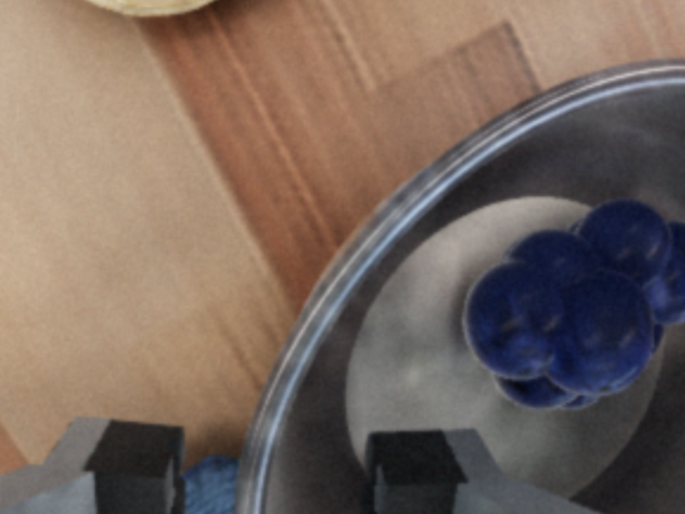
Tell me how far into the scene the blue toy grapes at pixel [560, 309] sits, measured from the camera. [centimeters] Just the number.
9.5
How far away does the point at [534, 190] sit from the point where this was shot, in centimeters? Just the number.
12.2
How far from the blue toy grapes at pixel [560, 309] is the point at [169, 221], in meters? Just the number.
0.065
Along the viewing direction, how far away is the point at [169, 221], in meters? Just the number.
0.111
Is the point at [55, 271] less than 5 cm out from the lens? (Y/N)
N
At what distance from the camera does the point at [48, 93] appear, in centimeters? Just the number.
10.2
